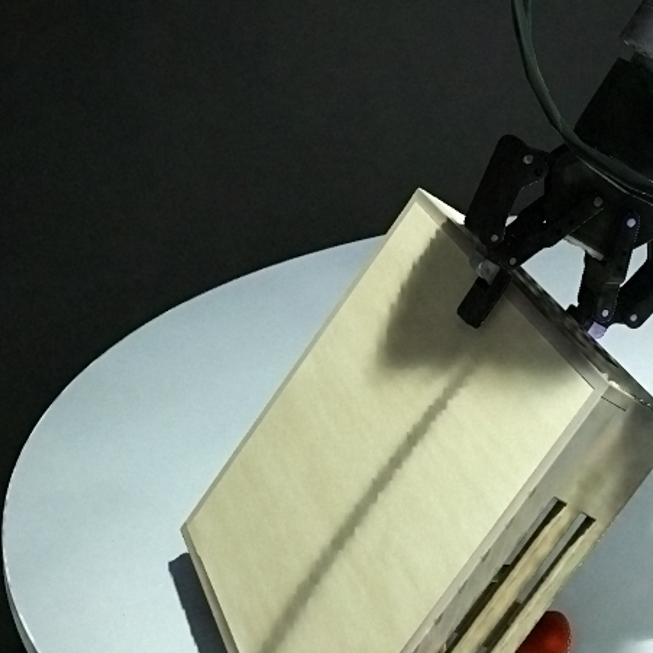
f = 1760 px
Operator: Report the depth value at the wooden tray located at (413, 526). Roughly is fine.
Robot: about 38 inches
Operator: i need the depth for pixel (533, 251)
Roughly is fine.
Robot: about 38 inches
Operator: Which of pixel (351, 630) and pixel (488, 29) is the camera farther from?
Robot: pixel (488, 29)
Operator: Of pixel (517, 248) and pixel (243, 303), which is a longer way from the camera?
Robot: pixel (243, 303)
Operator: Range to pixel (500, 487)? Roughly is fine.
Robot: about 36 inches
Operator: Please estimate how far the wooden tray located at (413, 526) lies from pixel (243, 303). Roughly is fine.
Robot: about 26 inches
